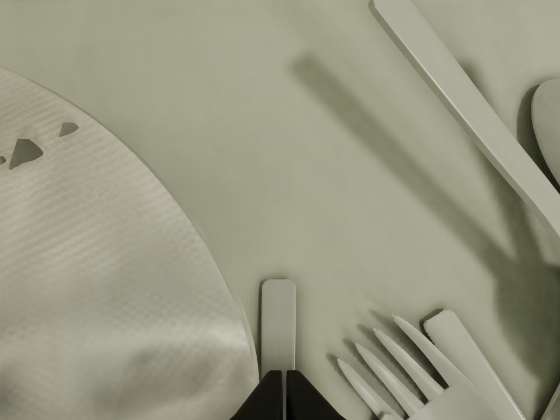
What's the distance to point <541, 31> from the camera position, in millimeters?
158 millimeters
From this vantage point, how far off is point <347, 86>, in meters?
0.155 meters
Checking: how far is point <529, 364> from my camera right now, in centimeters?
14.3 centimeters
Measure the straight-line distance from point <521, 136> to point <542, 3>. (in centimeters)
4.4 centimeters
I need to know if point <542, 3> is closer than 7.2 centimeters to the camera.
No
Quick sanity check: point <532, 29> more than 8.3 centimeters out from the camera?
Yes
